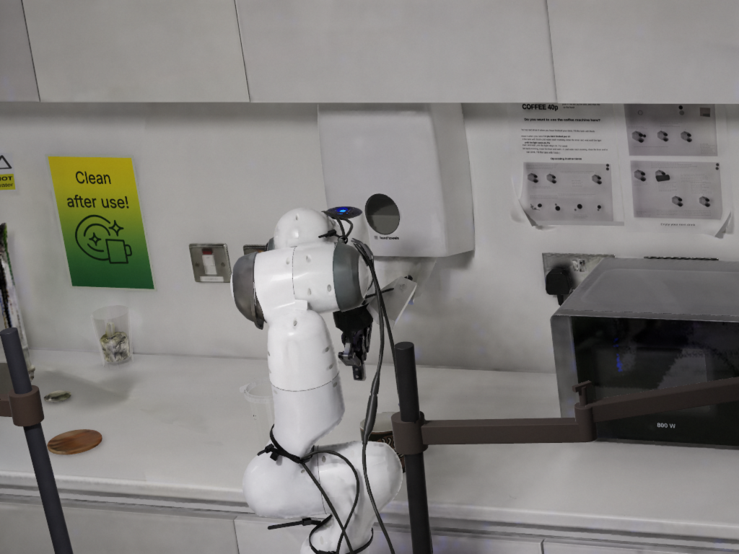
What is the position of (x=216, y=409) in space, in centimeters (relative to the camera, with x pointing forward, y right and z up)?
(476.0, -30.0, -26.0)

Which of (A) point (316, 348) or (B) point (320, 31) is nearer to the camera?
(A) point (316, 348)

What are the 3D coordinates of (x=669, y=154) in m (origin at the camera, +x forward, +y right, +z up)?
(4.447, 0.550, 0.226)

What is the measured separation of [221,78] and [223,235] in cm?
54.6

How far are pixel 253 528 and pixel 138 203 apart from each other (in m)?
0.858

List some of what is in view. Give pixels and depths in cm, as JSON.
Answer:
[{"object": "glass", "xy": [117, 347], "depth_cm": 500.9}, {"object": "brown round disc", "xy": [72, 443], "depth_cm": 467.7}, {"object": "black plug", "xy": [558, 283], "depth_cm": 461.3}]

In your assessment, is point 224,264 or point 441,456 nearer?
point 441,456

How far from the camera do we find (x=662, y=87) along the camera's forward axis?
4.089m

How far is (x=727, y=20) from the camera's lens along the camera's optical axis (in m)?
3.999

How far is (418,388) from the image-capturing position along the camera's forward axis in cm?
472.8

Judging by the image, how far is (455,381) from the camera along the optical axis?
4735 mm

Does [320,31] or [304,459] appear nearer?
[304,459]

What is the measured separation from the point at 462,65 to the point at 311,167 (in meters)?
0.622

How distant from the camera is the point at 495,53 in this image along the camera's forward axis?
4196 millimetres

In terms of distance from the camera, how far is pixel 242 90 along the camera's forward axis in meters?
4.429

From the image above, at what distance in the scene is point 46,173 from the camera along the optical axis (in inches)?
197.91

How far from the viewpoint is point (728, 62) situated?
4.024m

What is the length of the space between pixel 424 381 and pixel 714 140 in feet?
2.542
